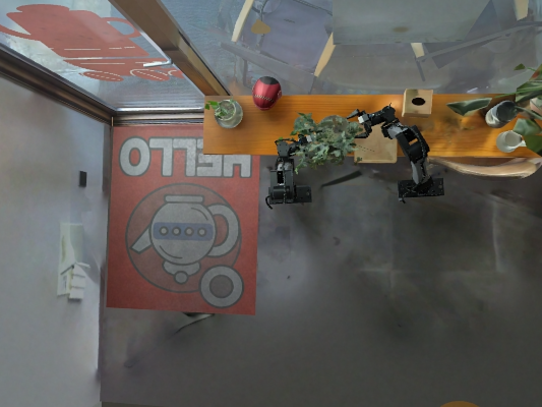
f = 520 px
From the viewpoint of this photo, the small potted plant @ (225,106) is 2.55 m away.
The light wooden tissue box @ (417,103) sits 2.50 m from the camera.
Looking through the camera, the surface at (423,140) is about 2.12 m away.
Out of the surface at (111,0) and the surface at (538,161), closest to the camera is the surface at (111,0).
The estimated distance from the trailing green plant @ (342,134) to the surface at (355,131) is 0.07 m.
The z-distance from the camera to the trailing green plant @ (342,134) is 2.32 m.
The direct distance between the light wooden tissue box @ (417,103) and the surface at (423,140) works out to 0.45 m.
